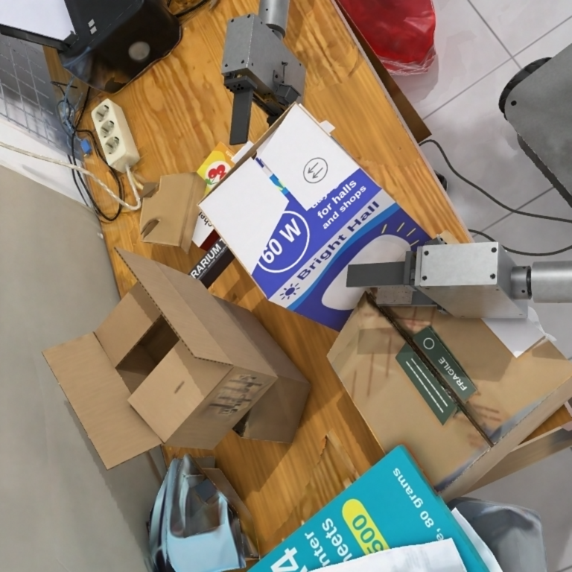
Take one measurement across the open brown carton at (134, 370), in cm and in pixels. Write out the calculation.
Physical size ≈ 24.1 cm
Opposite edges: (77, 417), (218, 303)
Size in pixels = √((218 − 77)² + (417 − 303)²) = 181 px
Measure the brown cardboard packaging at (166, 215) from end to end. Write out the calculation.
Physical size ≈ 12.6 cm
Opposite edges: (158, 245), (178, 173)
Size in pixels = √((178 − 158)² + (245 − 173)²) = 75 px
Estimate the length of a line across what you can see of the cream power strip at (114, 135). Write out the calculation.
Physical size ≈ 6.2 cm
Opposite edges: (100, 141), (129, 130)
Size in pixels = √((129 − 100)² + (141 − 130)²) = 31 px
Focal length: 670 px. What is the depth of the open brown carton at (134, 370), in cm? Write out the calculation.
Distance = focal length × physical size ÷ size in pixels = 670 × 24.1 ÷ 181 = 89.2 cm
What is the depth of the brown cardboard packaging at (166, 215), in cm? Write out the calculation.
Distance = focal length × physical size ÷ size in pixels = 670 × 12.6 ÷ 75 = 112.6 cm
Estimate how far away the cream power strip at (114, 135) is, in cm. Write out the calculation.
Distance = focal length × physical size ÷ size in pixels = 670 × 6.2 ÷ 31 = 134.0 cm
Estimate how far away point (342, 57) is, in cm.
114.3
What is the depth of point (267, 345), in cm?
100.9
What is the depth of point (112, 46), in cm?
130.7
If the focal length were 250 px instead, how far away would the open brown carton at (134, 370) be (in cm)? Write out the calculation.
Distance = focal length × physical size ÷ size in pixels = 250 × 24.1 ÷ 181 = 33.3 cm
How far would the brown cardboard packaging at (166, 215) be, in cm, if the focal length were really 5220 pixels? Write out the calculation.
Distance = focal length × physical size ÷ size in pixels = 5220 × 12.6 ÷ 75 = 877.0 cm
